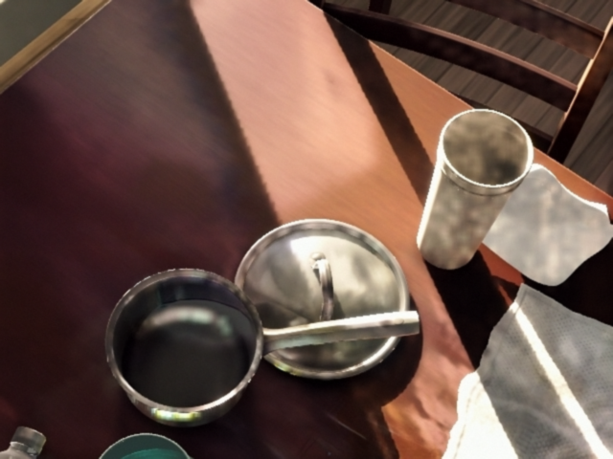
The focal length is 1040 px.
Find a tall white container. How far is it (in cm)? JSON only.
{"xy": [454, 208], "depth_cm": 104.9}
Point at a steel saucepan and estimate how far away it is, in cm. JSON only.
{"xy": [160, 327], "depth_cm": 110.0}
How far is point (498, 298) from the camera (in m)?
1.16
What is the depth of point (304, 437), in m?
1.06
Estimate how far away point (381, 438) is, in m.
1.07
